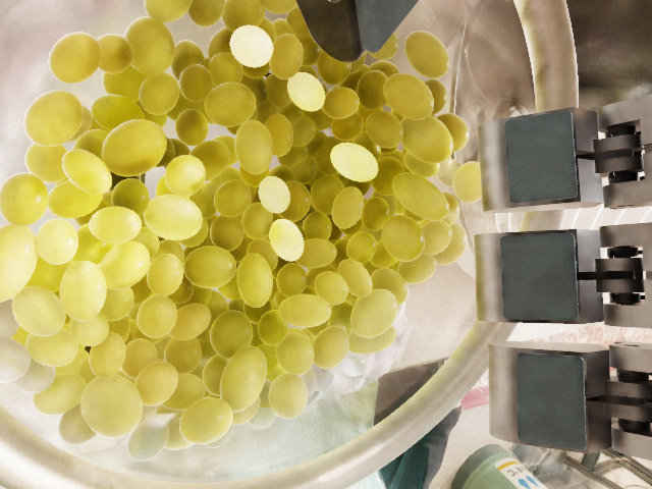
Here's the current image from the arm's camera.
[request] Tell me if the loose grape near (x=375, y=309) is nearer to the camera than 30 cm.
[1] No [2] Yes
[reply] [2] Yes
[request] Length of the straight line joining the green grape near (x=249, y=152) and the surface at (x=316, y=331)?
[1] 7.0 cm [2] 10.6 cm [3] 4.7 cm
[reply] [2] 10.6 cm
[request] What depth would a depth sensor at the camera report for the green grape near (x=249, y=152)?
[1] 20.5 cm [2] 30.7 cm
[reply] [1] 20.5 cm
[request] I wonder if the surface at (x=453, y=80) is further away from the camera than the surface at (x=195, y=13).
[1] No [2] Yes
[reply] [2] Yes
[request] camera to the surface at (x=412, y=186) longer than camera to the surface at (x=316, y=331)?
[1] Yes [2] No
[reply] [2] No
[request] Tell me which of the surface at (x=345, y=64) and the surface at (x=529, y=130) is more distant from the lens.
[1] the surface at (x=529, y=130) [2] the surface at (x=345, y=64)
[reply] [2] the surface at (x=345, y=64)
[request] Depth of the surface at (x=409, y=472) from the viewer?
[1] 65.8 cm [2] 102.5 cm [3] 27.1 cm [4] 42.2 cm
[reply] [1] 65.8 cm
